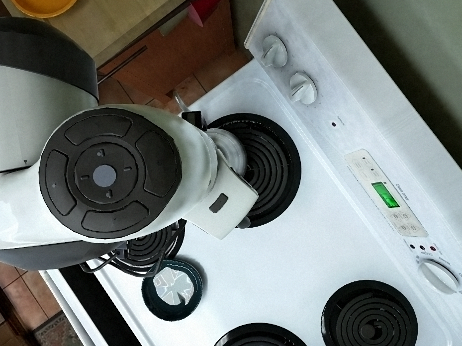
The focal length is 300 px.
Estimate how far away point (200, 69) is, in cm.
154.9
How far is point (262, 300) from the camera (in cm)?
63.2
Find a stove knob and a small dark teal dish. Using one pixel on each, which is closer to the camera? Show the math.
Stove knob: pixel (440, 284), depth ~ 41.7 cm
Small dark teal dish: pixel (166, 290), depth ~ 64.3 cm
Depths: 41.7 < 64.3
Closer to the camera: stove knob
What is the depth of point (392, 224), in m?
0.462
